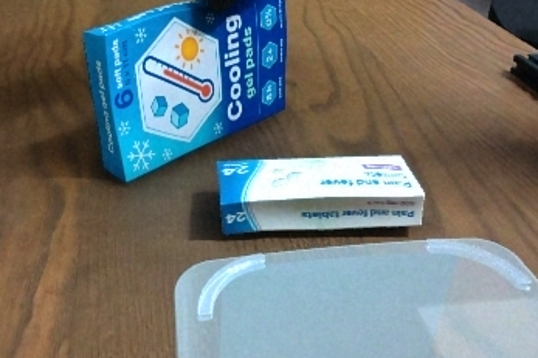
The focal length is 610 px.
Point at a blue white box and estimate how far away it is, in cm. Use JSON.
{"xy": [155, 84], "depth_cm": 41.5}
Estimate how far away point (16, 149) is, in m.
0.465
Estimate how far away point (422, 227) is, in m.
0.378
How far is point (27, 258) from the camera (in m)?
0.354
